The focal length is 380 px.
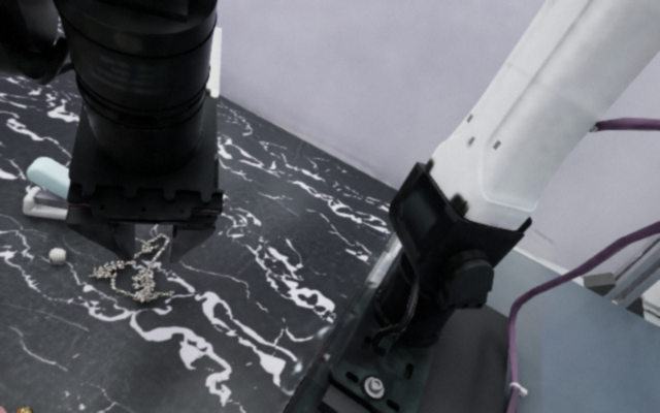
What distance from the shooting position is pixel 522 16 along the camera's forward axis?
43.1 centimetres

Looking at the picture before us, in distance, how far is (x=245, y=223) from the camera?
41.4 centimetres

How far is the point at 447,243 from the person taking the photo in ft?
0.808

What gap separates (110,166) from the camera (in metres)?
0.210

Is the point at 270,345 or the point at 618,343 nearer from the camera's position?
the point at 270,345

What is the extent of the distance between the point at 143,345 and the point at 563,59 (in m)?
0.321

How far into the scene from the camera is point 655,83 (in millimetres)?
421

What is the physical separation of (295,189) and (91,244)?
0.238m

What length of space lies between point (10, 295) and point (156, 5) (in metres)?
0.261

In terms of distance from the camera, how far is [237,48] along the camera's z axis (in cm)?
61.4

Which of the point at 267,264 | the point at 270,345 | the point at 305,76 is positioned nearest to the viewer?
the point at 270,345

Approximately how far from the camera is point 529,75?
0.682ft

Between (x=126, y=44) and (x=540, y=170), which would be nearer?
(x=126, y=44)

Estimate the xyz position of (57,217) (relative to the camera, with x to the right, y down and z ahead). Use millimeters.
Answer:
(-243, 10, 338)

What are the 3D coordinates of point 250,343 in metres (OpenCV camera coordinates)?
(-0.064, 0.109, 0.304)

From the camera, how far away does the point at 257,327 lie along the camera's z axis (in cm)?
31.7

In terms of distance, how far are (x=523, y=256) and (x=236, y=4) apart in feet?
1.856
